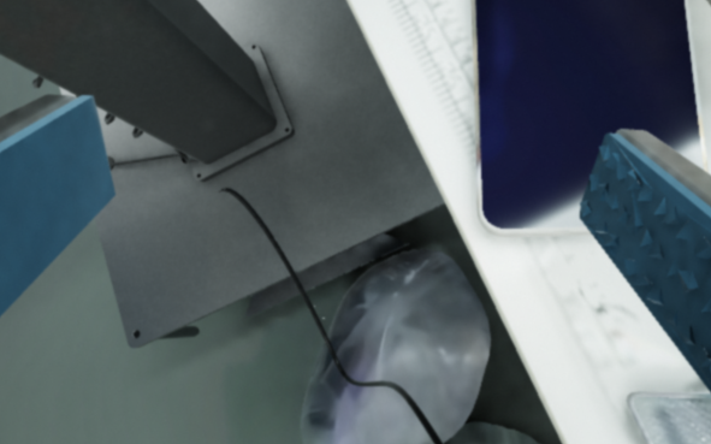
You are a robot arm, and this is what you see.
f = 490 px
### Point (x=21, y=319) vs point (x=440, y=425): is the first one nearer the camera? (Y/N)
N

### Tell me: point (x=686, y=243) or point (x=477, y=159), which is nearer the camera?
Point (x=686, y=243) is nearer the lens.

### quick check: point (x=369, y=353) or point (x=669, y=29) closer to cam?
Point (x=669, y=29), I think.

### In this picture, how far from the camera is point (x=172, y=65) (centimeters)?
The camera is 54.7 centimeters from point (x=172, y=65).

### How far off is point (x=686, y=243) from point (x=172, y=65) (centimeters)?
Around 56.7 centimeters.

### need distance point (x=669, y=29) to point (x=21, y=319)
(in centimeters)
Around 139.2 centimeters, point to point.

